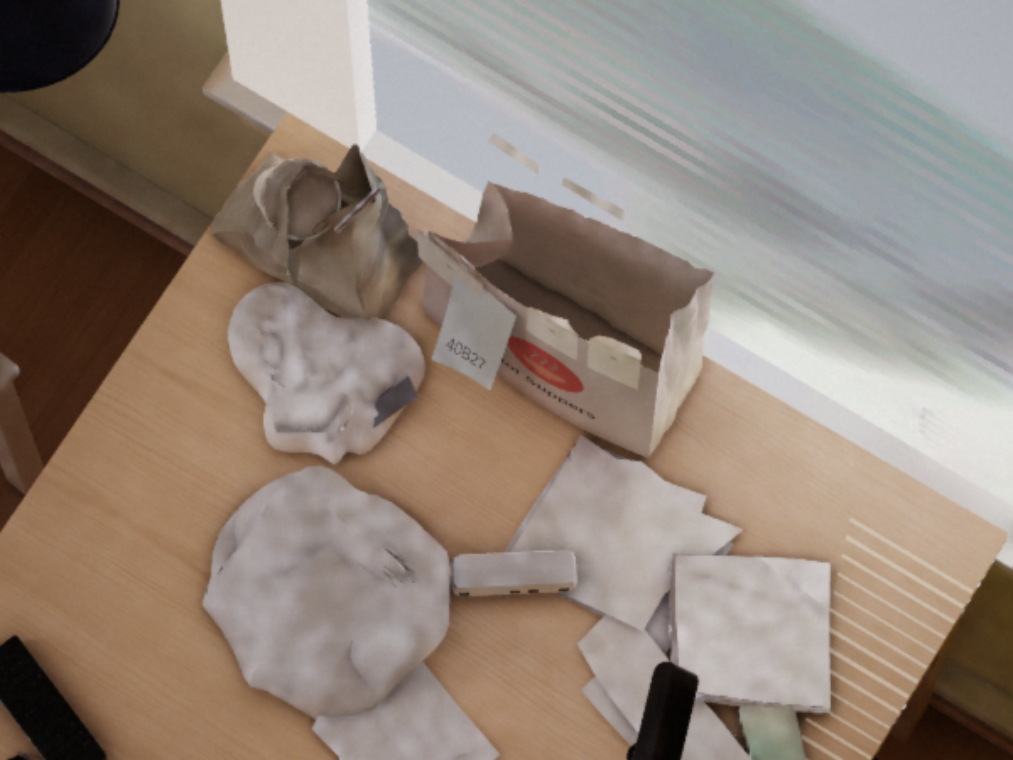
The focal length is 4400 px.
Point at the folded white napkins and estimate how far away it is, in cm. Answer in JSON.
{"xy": [721, 625], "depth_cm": 457.8}
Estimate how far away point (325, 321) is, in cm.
464.1
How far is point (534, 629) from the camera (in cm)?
459.2
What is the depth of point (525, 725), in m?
4.562
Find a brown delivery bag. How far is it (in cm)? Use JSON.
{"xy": [578, 352], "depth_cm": 443.1}
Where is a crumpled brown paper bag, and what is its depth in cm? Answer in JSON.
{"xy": [341, 262], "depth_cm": 456.9}
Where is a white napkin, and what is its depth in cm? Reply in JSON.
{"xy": [373, 750], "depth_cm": 455.1}
